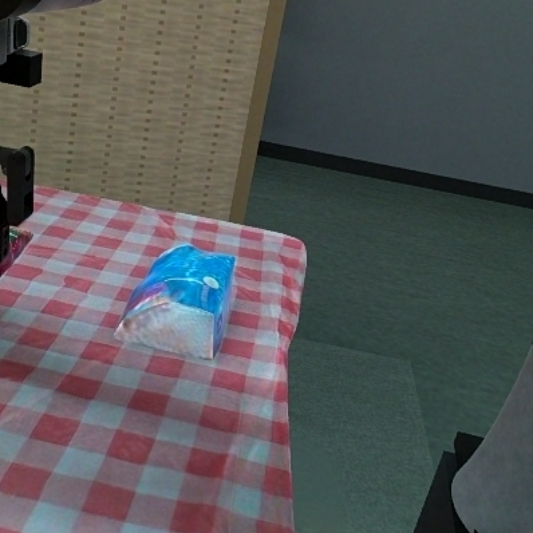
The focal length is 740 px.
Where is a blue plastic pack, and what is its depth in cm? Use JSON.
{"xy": [162, 307], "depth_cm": 70.3}
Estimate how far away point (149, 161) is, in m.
1.37
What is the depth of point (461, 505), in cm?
56.7
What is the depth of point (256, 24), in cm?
130.7
